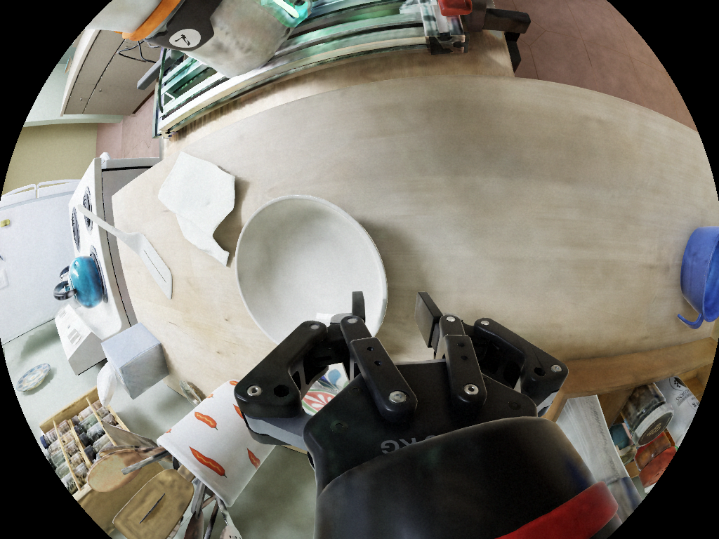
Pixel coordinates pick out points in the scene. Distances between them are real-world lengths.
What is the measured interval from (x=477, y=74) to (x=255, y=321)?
347 mm

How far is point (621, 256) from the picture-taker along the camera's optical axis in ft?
0.484

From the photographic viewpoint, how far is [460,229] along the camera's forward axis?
0.647 feet

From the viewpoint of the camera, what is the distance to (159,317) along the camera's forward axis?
40.7 cm

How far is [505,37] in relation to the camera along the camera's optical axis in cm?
17.1

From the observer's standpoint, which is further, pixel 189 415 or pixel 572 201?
pixel 189 415

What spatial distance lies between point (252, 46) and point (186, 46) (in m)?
0.077

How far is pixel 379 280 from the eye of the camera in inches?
7.84

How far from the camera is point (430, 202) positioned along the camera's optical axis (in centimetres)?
19.9

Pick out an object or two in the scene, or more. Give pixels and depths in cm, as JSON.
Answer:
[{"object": "white napkin", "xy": [187, 192], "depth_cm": 25.8}, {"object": "tissue box", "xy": [149, 366], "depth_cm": 40.9}, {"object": "spatula", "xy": [155, 260], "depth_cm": 35.0}]

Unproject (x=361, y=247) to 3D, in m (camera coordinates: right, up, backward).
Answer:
(0.001, 0.019, -0.211)

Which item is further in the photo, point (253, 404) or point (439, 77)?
point (439, 77)

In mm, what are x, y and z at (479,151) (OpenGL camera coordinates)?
(98, 96, -174)

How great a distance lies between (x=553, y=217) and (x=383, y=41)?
236 millimetres

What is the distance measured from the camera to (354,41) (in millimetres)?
188

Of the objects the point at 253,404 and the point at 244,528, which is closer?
the point at 253,404

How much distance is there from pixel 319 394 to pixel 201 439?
0.176m

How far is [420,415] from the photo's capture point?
0.069 m
